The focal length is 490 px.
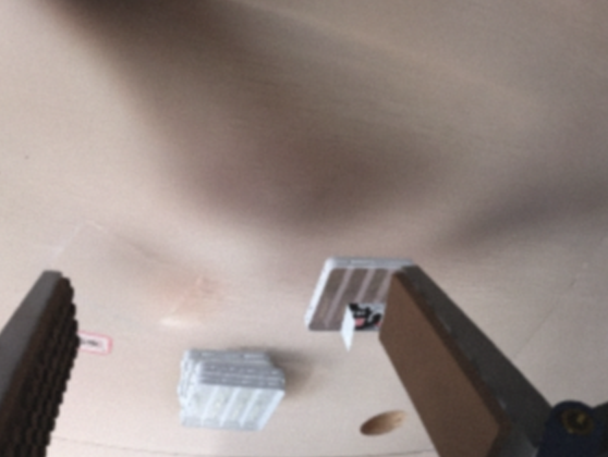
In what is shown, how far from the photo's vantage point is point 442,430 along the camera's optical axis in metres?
0.090

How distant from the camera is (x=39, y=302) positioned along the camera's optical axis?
8.9 centimetres

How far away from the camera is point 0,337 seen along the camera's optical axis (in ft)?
0.251

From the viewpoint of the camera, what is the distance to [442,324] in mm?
99

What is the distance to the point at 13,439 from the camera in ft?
0.199

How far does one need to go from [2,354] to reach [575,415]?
9.6 centimetres

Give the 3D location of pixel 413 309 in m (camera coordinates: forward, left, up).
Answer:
(0.107, -0.025, -0.018)

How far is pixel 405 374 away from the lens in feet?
0.359

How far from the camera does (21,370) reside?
0.234 feet

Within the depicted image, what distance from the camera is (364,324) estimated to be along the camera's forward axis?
360 millimetres

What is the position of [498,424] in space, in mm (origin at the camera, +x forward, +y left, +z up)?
(73, -33, -33)

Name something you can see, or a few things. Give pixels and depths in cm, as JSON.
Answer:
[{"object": "clear plastic box", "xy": [230, 398], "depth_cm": 34.2}]

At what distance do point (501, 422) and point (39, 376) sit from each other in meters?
0.079
